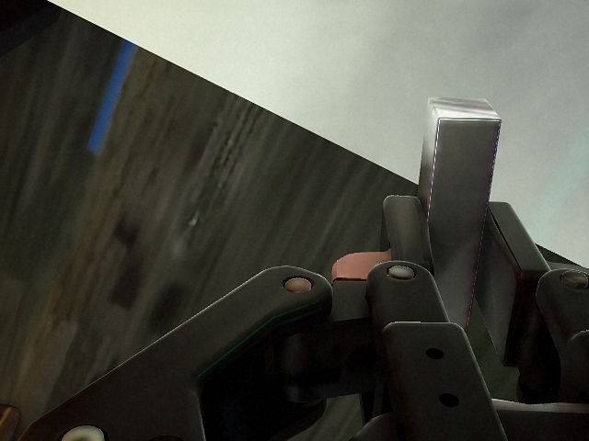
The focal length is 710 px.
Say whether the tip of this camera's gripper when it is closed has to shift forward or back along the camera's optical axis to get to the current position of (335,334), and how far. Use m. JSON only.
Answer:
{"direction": "back", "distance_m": 0.051}

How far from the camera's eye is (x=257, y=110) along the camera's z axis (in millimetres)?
1018

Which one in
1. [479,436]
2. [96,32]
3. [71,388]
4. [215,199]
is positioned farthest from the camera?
[71,388]

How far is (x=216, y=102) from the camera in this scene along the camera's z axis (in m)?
1.013

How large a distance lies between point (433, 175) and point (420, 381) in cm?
6.6

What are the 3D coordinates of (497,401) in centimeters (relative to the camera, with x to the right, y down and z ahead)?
(2.8, 2.5, 9.9)

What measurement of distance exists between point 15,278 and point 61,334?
0.126 metres

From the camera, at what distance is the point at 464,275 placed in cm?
15.7

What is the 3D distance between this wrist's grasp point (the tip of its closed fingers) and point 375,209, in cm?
92.0

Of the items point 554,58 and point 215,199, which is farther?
point 215,199

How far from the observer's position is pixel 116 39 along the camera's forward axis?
97.5 centimetres

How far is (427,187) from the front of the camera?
152 millimetres

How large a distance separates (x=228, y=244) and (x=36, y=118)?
343mm

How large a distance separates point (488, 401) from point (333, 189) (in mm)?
988

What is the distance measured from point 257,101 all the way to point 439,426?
21.0 cm

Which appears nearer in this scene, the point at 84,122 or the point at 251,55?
the point at 251,55

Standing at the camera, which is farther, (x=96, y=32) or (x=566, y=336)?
(x=96, y=32)

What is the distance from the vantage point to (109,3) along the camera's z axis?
261 mm

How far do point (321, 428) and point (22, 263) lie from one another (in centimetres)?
59.9

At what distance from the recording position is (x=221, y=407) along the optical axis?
0.105 meters

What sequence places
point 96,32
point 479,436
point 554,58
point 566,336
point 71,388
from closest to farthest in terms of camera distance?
point 479,436 < point 566,336 < point 554,58 < point 96,32 < point 71,388

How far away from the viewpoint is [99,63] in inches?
39.03

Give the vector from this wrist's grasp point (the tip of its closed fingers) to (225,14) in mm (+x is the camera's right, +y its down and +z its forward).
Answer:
(-61, -80, 92)

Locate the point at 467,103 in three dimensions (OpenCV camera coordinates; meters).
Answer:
(0.037, -0.025, 0.153)

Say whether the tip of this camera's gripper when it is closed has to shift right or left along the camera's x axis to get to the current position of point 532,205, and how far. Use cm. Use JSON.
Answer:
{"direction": "right", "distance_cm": 6.4}

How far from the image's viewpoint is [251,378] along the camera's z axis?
123 mm

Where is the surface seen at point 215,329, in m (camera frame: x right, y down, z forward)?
(-0.012, 0.016, 0.107)
